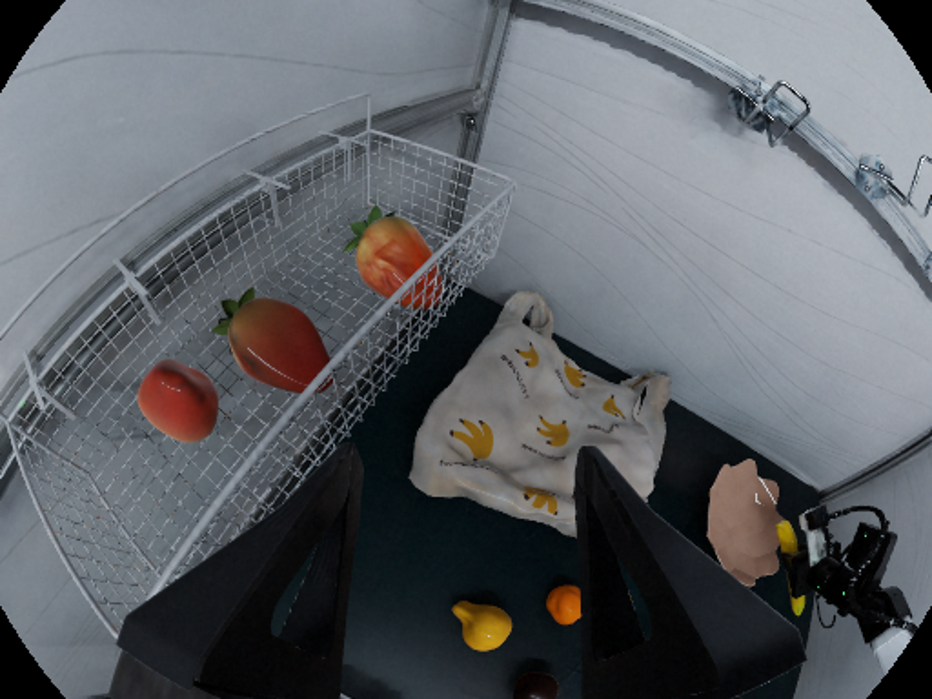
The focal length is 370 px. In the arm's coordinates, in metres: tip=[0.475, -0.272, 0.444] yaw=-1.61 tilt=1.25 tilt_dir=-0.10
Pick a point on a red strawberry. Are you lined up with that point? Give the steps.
Red strawberry: pixel (390, 263)
Spot straight below the gripper: (410, 552)
Gap right in the picture ≈ -0.046 m
Gap up in the picture ≈ 0.152 m
Picture right, in the arm's axes = (cos(yaw), sin(yaw)) = (cos(-1.61), sin(-1.61)) = (-0.039, -0.999)
Picture up, in the arm's axes = (-sin(yaw), cos(yaw)) = (0.999, -0.039)
Move = gap right × picture right + gap up × picture up = -0.046 × (-0.039, -0.999) + 0.152 × (0.999, -0.039) = (0.154, 0.040) m
Target = tip + move = (0.475, -0.272) + (0.154, 0.040) = (0.629, -0.232) m
Distance to move = √(0.154² + 0.040²) = 0.159 m
Lined up (within 0.02 m)? 0.159 ≥ 0.02, so no
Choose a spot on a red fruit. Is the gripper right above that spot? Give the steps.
Red fruit: pixel (288, 343)
Spot straight below the gripper: (410, 552)
Gap right in the picture ≈ -0.096 m
Gap up in the picture ≈ 0.082 m
Picture right, in the arm's axes = (cos(yaw), sin(yaw)) = (cos(-1.61), sin(-1.61)) = (-0.039, -0.999)
Picture up, in the arm's axes = (-sin(yaw), cos(yaw)) = (0.999, -0.039)
Move = gap right × picture right + gap up × picture up = -0.096 × (-0.039, -0.999) + 0.082 × (0.999, -0.039) = (0.086, 0.093) m
Target = tip + move = (0.475, -0.272) + (0.086, 0.093) = (0.561, -0.179) m
Distance to move = √(0.086² + 0.093²) = 0.127 m
Lined up (within 0.02 m)? 0.127 ≥ 0.02, so no
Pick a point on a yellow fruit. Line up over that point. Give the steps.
Yellow fruit: pixel (483, 621)
Spot straight below the gripper: (410, 552)
Gap right in the picture ≈ 0.092 m
Gap up in the picture ≈ -0.089 m
Picture right, in the arm's axes = (cos(yaw), sin(yaw)) = (cos(-1.61), sin(-1.61)) = (-0.039, -0.999)
Picture up, in the arm's axes = (-sin(yaw), cos(yaw)) = (0.999, -0.039)
Move = gap right × picture right + gap up × picture up = 0.092 × (-0.039, -0.999) + (-0.089) × (0.999, -0.039) = (-0.092, -0.088) m
Target = tip + move = (0.475, -0.272) + (-0.092, -0.088) = (0.383, -0.360) m
Distance to move = √((-0.092)² + (-0.088)²) = 0.127 m
Lined up to begin with (within 0.02 m)? 0.127 ≥ 0.02, so no
